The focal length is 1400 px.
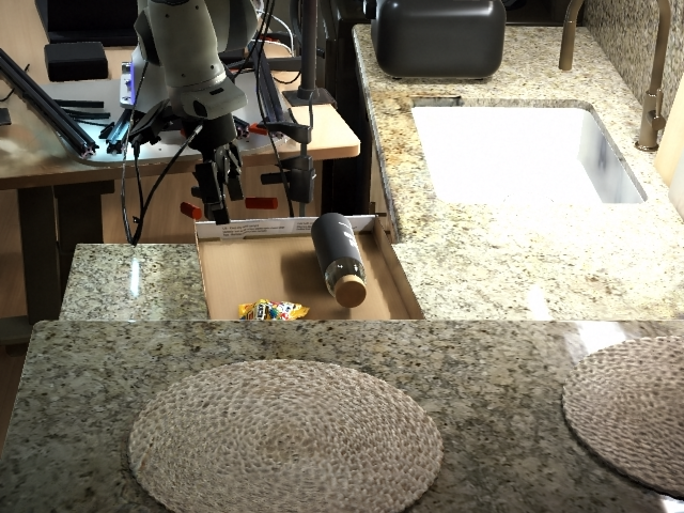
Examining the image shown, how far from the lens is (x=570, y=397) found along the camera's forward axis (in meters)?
1.81

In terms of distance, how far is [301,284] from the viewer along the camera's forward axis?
2303mm

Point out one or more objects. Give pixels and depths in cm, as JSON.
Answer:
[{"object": "black bottle", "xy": [331, 252], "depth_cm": 227.0}]

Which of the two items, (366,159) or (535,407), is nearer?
(535,407)

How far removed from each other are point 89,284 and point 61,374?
47.6 centimetres

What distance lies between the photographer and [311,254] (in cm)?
239.8

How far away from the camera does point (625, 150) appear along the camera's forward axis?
113.12 inches

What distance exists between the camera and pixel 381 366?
187.0 centimetres

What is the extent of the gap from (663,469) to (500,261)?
785mm

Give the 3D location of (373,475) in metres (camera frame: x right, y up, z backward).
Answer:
(0.037, -0.257, -1.645)

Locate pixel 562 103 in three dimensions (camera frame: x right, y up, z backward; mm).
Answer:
(495, 344, -3129)

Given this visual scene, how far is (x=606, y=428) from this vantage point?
5.734ft

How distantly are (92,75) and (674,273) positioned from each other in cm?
122.3

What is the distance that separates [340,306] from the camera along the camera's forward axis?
2.24m

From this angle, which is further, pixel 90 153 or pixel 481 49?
pixel 481 49

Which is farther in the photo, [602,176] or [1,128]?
[602,176]

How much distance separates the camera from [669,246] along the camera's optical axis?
2.48 m

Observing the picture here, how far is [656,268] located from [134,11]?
1.29 meters
